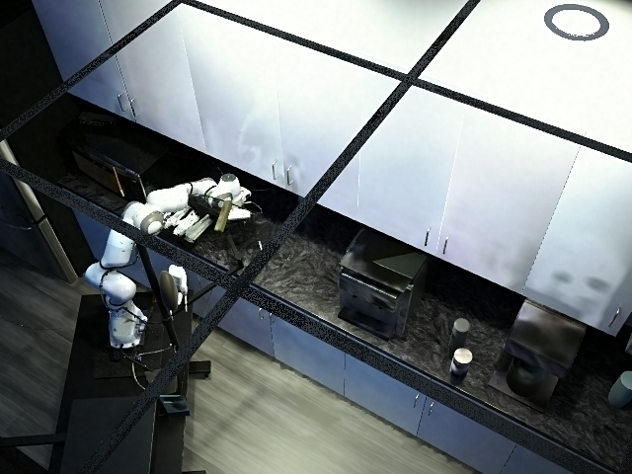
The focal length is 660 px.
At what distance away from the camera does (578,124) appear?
2.03m

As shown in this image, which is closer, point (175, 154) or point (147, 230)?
point (147, 230)

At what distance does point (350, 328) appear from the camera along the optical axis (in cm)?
316.9

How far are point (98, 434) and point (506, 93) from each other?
7.035 ft

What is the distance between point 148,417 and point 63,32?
1.88m

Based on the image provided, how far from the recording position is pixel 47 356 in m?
3.99

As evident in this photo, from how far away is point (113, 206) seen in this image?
3.69 m

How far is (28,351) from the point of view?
13.184 ft

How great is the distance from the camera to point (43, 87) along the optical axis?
3.45 m

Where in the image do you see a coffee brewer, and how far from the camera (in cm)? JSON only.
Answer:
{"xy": [529, 334], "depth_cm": 264.2}

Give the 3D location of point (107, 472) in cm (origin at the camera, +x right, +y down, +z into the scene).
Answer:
(-86.3, 97.4, 272.8)

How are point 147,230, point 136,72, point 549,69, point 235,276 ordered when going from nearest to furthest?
point 549,69, point 147,230, point 136,72, point 235,276

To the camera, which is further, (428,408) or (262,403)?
(262,403)

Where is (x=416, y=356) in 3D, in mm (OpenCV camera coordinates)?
(466, 558, 3066)

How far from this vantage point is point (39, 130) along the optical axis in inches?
139.52

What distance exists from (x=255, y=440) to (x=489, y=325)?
4.729ft

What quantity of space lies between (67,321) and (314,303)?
179.8 cm

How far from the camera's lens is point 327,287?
3318mm
